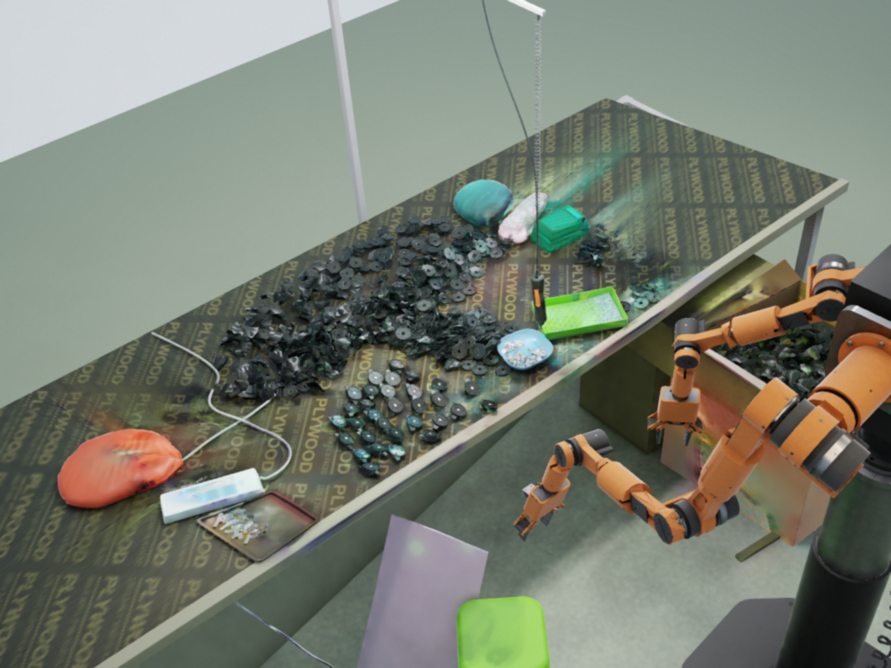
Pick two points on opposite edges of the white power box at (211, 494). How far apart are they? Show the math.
Physical span ≈ 24.7 cm
Opposite edges: (161, 509), (260, 480)
Apparent span = sqrt((260 - 161)^2 + (509 - 480)^2) = 103 px
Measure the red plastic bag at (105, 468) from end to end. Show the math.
Physical span ≈ 29.3 cm
Opposite edges: (58, 488), (171, 443)
Apparent span = sqrt((171 - 58)^2 + (488 - 443)^2) = 122 px
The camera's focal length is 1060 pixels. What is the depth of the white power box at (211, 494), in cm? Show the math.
Depth = focal length * physical span / apparent span = 1060 * 24.7 / 103 = 254.2 cm
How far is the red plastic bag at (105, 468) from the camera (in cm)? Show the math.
Depth = focal length * physical span / apparent span = 1060 * 29.3 / 122 = 254.6 cm
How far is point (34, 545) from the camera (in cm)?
256.9
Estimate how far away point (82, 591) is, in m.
2.461
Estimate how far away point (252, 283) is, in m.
3.267
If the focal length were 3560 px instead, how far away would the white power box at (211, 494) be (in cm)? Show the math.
Depth = focal length * physical span / apparent span = 3560 * 24.7 / 103 = 853.7 cm
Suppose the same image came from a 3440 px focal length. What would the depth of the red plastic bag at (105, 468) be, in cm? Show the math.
Depth = focal length * physical span / apparent span = 3440 * 29.3 / 122 = 826.2 cm
